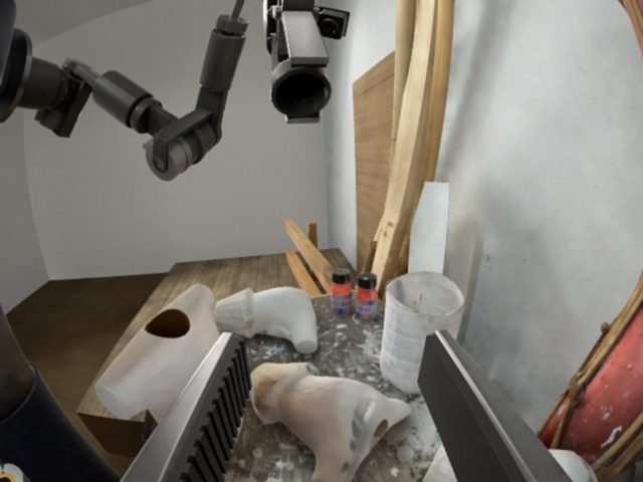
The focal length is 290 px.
the orange paint bottle seen at x=343, y=298 z-depth: 52.4 cm
the red-orange paint bottle seen at x=370, y=306 z-depth: 50.2 cm
the surface at x=68, y=79 z-depth: 37.1 cm
